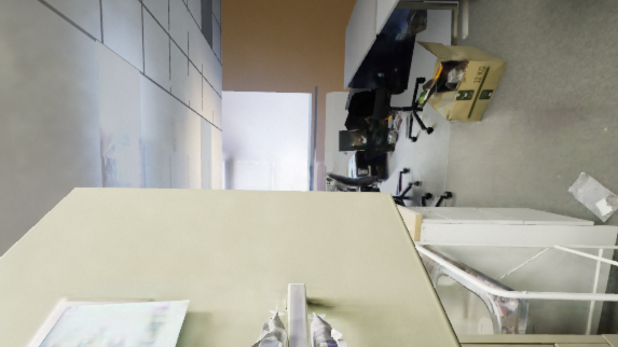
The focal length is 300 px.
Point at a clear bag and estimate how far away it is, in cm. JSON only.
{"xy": [606, 206], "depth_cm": 137.9}
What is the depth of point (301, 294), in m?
0.161
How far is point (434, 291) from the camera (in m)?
0.200
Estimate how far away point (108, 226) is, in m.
0.243
